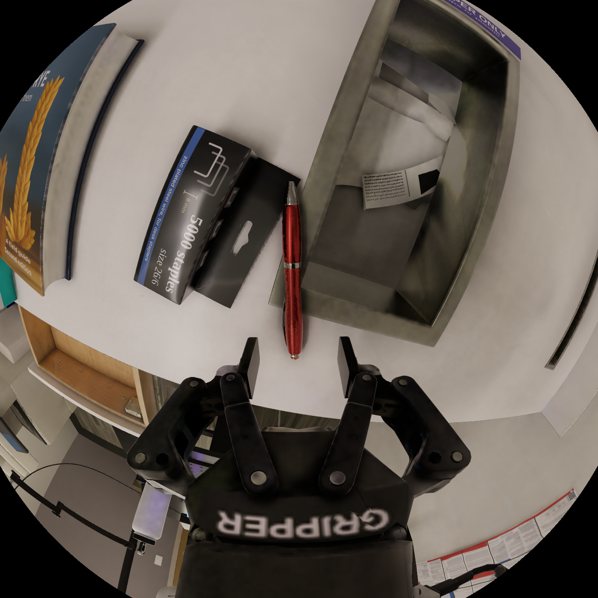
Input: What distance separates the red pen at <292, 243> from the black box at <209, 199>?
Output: 2.3 inches
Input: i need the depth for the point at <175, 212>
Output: 4.7 inches
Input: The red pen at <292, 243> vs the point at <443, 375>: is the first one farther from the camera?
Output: No
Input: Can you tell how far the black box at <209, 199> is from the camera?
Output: 4.6 inches
